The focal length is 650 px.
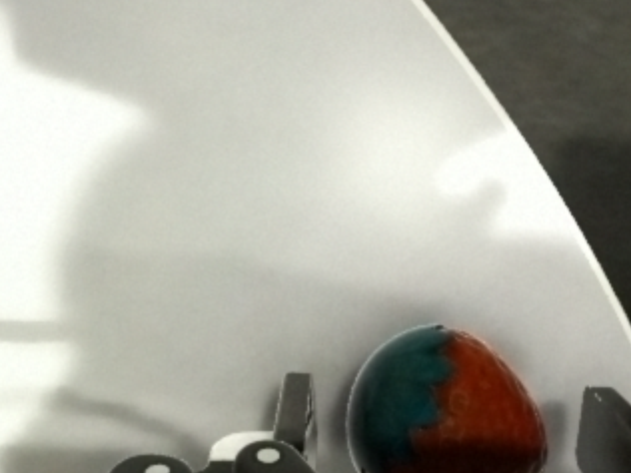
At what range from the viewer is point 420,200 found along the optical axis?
166 millimetres

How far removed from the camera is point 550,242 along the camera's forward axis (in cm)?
16.8

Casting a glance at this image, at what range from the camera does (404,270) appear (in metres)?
0.170

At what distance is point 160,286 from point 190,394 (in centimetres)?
3.1

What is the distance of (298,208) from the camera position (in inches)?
6.56

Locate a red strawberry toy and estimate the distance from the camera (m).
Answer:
(418,394), 0.138 m

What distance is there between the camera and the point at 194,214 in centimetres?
16.7

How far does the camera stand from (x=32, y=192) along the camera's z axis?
0.546 ft

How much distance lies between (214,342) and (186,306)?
0.040ft

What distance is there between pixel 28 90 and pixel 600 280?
15.3 centimetres

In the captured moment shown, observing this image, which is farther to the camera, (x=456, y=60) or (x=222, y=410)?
(x=222, y=410)

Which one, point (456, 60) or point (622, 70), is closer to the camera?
point (456, 60)

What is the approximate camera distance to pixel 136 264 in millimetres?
170

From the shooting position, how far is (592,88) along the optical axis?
881mm

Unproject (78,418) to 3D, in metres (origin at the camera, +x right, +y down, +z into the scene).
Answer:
(-0.065, 0.050, 0.180)

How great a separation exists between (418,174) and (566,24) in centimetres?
81.0

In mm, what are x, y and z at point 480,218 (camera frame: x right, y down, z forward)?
(42, -5, 167)
